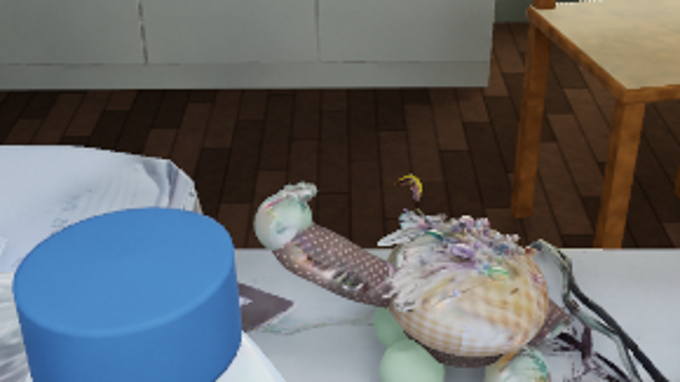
The turtle-shaped figurine near (498,296) is how far from the camera? Reply in plain English. -> The turtle-shaped figurine near (498,296) has a depth from the camera of 450 millimeters.
I'd like the distance from the camera to the black power cord near (613,329). Reply in plain English. -> The black power cord near (613,329) has a depth from the camera of 471 millimeters.
Please tell me the depth of the point at (437,289) as seen from the camera. Reply in plain English. -> Relative to the camera, the point at (437,289) sits at a depth of 451 millimeters.
For the point at (92,362) and the point at (568,333), whose distance to the camera is larger? Reply in plain English. -> Between the point at (568,333) and the point at (92,362), the one that lies farther from the camera is the point at (568,333).
How far into the scene is the point at (141,291), counting from the camera? Reply in plain English. -> The distance between the lens and the point at (141,291) is 157 millimeters.
